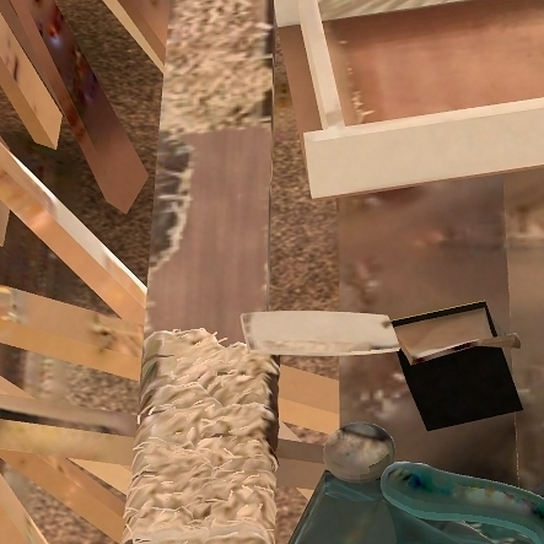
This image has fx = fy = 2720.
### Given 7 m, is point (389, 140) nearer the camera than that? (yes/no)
Yes.

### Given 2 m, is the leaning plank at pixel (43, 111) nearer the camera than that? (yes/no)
No.

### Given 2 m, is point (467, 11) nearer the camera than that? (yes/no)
No.

